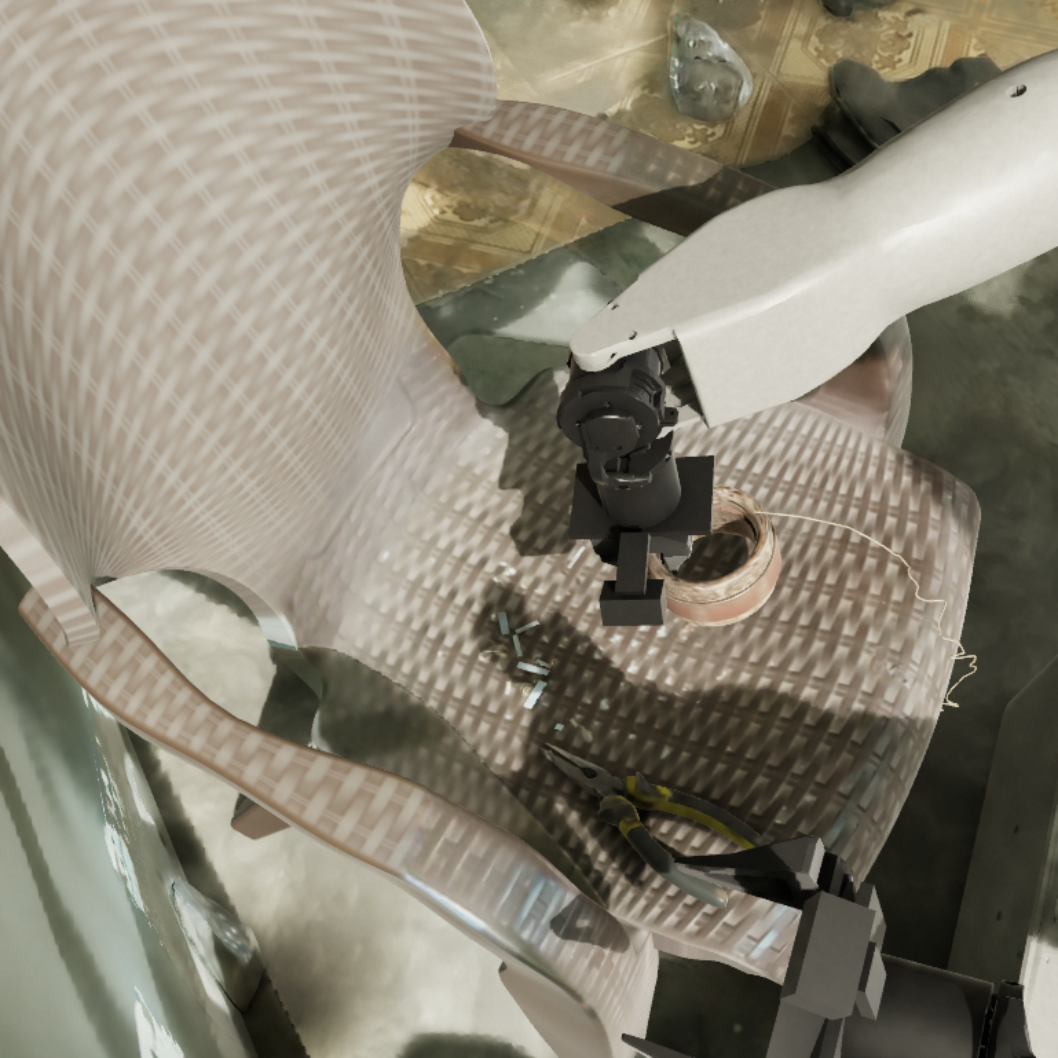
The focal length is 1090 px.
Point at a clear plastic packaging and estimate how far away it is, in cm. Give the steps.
Pixel: (727, 90)
Edges: (670, 66), (745, 66)
Size in the image = 745 - 670 = 75 px
True size ≈ 11.3 cm
Distance from the camera = focal length × true size / size in the image = 1090 × 11.3 / 75 = 164.2 cm
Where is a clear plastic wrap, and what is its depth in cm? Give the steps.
Pixel: (229, 952)
Edges: (186, 881), (255, 990)
Size in the image = √((255 - 186)² + (990 - 881)²) = 129 px
True size ≈ 12.9 cm
Distance from the camera = focal length × true size / size in the image = 1090 × 12.9 / 129 = 109.0 cm
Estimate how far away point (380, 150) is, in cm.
86.2
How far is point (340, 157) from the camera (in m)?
0.842
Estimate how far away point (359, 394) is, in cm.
91.2
